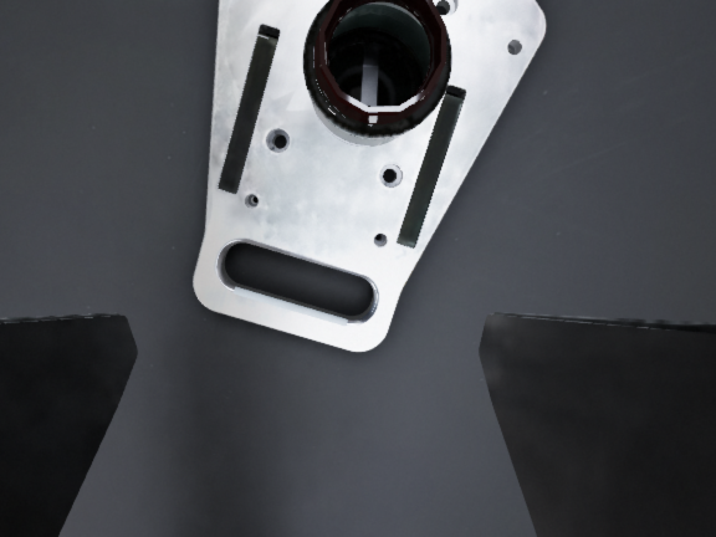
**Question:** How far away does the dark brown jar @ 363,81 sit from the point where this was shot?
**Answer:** roughly 31.3 centimetres

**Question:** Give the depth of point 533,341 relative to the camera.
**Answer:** roughly 8.8 centimetres

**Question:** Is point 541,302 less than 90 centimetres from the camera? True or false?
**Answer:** true

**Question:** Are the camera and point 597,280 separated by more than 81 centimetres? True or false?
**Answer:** false

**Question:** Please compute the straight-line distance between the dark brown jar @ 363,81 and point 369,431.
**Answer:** roughly 22.7 centimetres

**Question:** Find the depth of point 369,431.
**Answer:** roughly 37.4 centimetres

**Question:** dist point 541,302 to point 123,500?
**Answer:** roughly 31.6 centimetres

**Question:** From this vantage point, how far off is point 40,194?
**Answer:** roughly 33.8 centimetres

